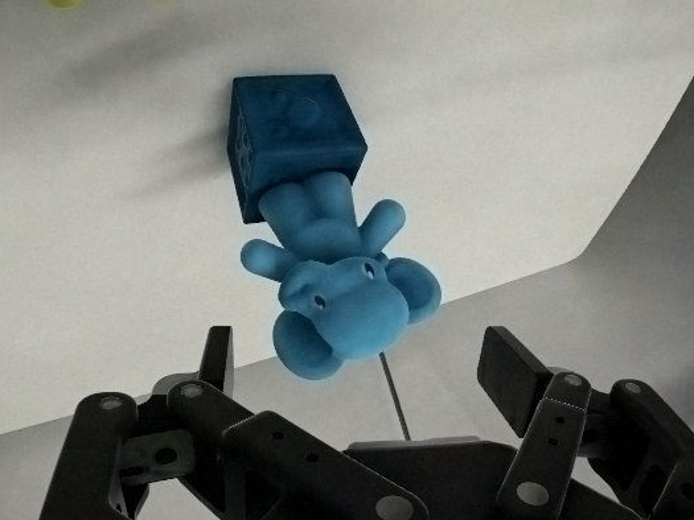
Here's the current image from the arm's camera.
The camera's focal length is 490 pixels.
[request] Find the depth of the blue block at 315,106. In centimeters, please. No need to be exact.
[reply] 23 cm.
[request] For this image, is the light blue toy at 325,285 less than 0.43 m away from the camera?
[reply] Yep.
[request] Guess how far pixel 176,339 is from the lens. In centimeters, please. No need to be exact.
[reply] 49 cm.
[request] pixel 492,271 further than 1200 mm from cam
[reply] Nope.
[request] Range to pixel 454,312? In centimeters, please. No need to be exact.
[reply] 65 cm.
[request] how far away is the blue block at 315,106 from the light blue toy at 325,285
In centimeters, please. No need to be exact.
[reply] 9 cm.
